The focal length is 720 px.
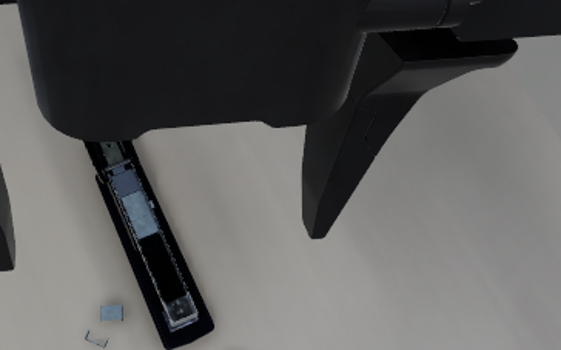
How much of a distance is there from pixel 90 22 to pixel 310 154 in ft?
0.440

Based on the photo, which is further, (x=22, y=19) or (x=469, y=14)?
(x=469, y=14)

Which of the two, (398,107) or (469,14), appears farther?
(398,107)

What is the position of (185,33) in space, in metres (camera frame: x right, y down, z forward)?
(-0.012, -0.017, 0.088)

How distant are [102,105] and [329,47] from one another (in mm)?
31

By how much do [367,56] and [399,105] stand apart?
0.016m

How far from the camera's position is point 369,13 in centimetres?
9.4

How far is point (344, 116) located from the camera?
190mm

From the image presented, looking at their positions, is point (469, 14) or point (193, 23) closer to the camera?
point (193, 23)

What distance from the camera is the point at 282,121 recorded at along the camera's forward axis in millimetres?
106

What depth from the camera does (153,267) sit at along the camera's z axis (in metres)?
0.413

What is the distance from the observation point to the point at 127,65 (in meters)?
0.090

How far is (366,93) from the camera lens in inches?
7.00

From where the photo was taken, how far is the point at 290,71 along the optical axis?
0.097 metres

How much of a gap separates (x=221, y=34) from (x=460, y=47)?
0.092 meters

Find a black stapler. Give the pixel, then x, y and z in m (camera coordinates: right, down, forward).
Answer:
(159, 259), at (-0.070, 0.049, 0.415)

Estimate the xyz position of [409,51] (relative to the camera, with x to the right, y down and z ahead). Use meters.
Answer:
(0.028, -0.027, 0.164)

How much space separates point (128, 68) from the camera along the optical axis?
3.55 inches
